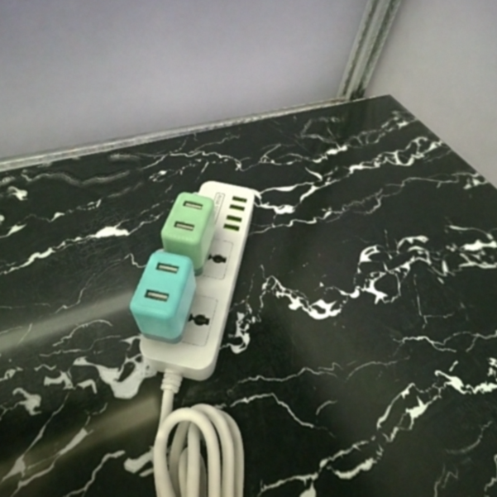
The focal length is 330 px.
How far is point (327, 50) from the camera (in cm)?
46.4
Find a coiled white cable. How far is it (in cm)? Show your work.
Position in the image: (189, 480)
Opposite edges: (154, 450), (243, 450)
Size in pixels = 243 - 154 = 89 px
Actual size ~ 5.0 cm
Depth = focal length * actual size / size in pixels = 330 * 5.0 / 89 = 18.5 cm
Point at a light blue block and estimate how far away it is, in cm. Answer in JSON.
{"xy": [161, 295], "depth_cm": 18.2}
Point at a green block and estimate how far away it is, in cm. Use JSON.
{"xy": [193, 238], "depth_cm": 20.4}
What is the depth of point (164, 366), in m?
0.21
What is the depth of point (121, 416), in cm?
21.2
